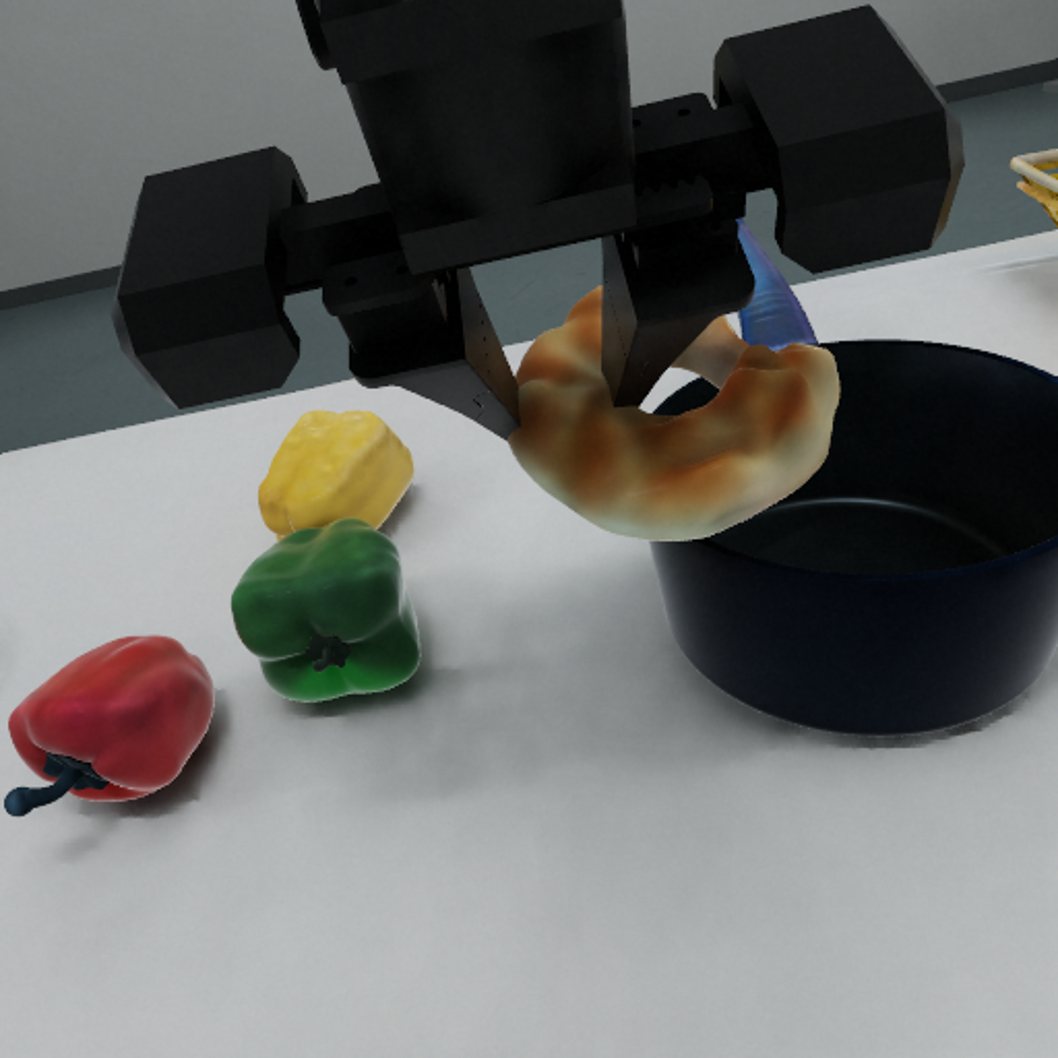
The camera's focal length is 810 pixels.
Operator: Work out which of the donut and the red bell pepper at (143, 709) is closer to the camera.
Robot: donut
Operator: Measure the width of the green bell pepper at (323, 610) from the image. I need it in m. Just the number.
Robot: 0.070
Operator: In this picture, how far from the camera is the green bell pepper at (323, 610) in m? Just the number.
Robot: 0.326
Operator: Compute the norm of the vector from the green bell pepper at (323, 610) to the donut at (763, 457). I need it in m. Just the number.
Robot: 0.187
